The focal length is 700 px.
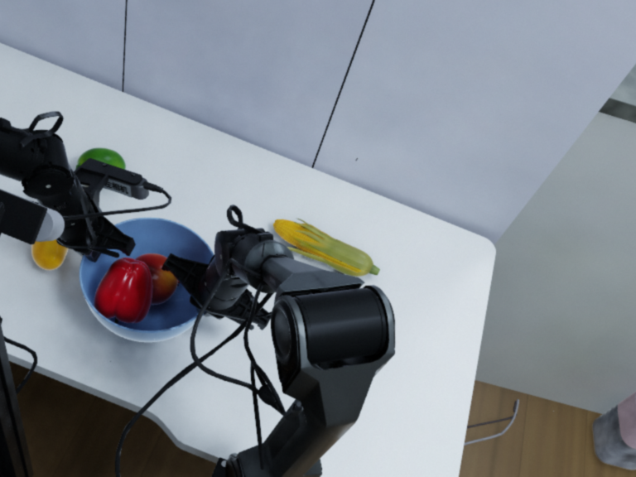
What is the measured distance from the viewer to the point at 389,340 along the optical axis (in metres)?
0.605

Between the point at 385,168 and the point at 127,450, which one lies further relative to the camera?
the point at 127,450

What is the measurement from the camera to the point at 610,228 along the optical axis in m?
1.498

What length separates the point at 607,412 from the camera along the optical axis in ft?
6.613

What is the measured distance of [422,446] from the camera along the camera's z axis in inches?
42.74

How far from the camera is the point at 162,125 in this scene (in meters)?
1.344

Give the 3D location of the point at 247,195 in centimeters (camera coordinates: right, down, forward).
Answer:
(-13.0, -7.8, 129.3)

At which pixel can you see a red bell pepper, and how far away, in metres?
(128, 296), 0.974 metres

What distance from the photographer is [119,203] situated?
1212 mm

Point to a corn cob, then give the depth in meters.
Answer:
[350,259], 1.211 meters

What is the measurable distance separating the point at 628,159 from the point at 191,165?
82.5 cm

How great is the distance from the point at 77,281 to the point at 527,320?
116.0 centimetres

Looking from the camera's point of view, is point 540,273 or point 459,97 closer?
point 459,97

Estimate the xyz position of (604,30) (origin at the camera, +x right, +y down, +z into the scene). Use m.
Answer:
(0.411, -0.298, 1.015)

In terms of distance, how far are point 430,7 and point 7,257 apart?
759 mm

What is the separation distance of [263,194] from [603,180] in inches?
26.40

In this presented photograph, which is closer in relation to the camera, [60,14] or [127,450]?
[60,14]

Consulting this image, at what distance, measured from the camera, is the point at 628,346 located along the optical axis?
182.4 cm

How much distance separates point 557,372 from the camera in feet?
6.469
